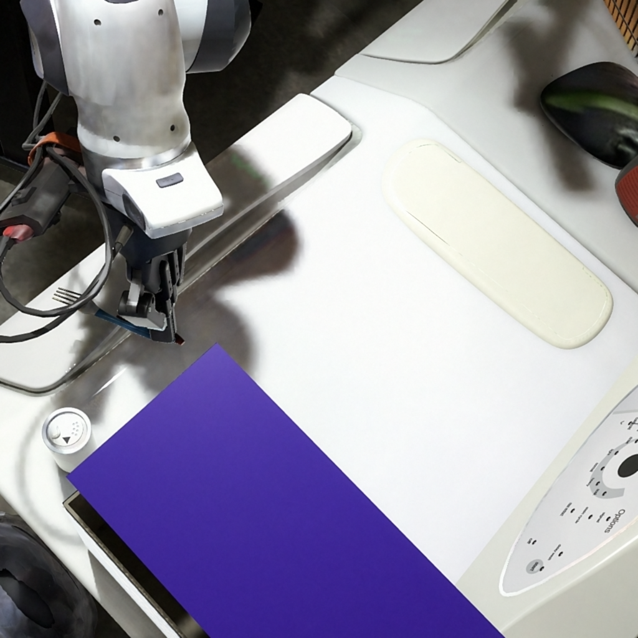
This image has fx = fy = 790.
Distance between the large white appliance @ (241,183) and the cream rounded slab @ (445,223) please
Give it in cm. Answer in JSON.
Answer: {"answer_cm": 25.5}
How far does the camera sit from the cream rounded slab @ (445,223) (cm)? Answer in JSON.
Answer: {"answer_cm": 94.6}
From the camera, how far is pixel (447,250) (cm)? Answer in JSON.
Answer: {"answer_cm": 93.4}
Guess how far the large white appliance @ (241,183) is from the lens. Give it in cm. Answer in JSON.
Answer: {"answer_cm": 97.1}
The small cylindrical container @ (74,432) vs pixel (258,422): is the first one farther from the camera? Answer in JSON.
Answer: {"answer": true}
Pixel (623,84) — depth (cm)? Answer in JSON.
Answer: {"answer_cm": 107.2}
